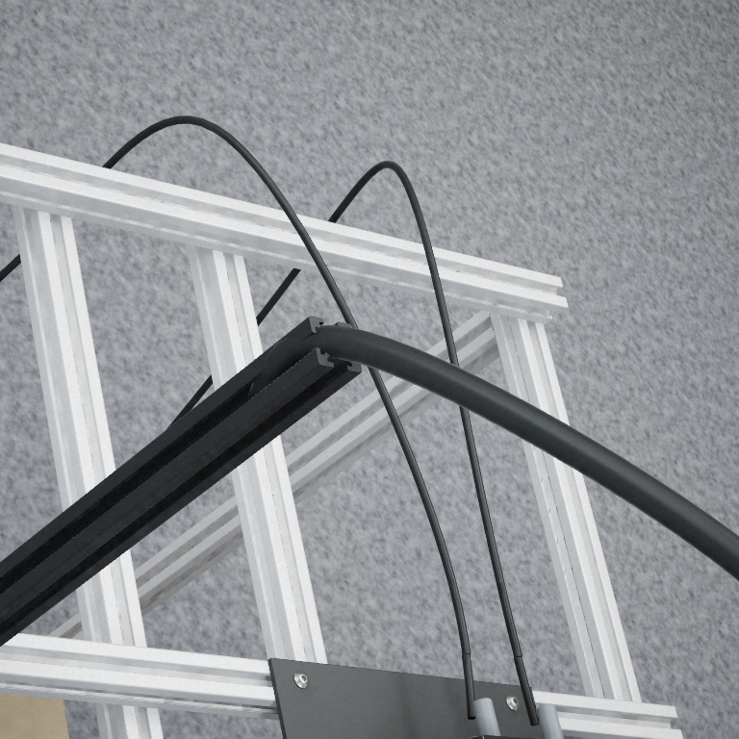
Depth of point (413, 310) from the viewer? Close to 244 centimetres.
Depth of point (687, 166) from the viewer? Close to 282 centimetres.
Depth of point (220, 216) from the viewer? Close to 140 centimetres.
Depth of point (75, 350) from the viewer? Close to 133 centimetres.
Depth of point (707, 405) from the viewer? Close to 265 centimetres.
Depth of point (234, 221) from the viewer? Close to 141 centimetres.
